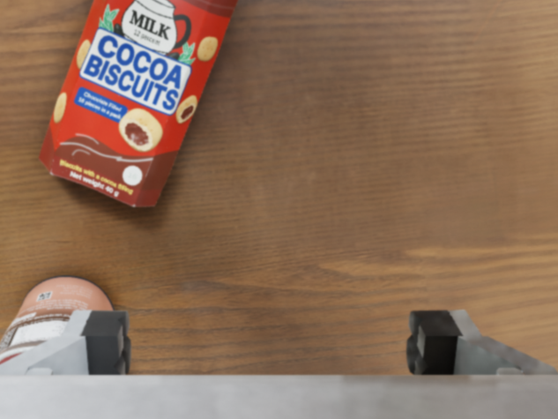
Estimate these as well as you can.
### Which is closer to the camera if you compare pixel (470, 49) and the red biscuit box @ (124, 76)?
The red biscuit box @ (124, 76)

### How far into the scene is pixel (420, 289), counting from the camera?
0.509 m

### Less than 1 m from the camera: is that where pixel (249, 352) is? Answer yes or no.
Yes

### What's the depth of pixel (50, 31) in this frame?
0.427 m

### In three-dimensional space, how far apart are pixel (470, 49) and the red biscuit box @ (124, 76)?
0.221 m

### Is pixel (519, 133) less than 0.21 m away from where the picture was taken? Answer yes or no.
No

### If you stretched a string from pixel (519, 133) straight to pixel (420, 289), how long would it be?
0.126 m

